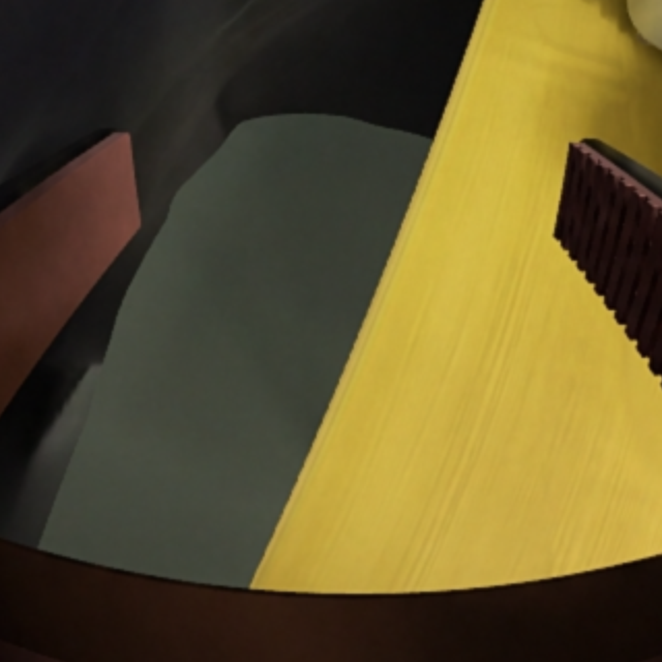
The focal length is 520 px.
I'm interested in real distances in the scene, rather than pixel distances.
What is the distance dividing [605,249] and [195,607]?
7.6 centimetres

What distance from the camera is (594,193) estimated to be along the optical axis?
7.6cm

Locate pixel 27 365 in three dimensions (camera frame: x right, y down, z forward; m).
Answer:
(-0.039, 0.006, 0.060)

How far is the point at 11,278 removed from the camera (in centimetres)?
5.5

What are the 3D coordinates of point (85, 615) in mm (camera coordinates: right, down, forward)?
(-10, 13, 19)

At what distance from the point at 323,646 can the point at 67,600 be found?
11mm

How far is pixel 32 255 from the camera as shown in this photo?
59 mm

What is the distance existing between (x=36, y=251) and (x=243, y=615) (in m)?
0.057

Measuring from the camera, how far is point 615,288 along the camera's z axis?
71 mm

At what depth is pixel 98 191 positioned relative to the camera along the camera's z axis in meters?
0.076

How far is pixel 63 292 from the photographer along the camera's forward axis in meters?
0.068

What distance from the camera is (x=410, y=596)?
21 millimetres

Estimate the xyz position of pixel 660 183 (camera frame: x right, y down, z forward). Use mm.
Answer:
(49, -19, 64)

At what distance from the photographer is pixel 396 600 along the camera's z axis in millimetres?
20

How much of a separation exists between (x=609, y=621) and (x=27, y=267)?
0.067 metres

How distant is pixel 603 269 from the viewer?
75mm
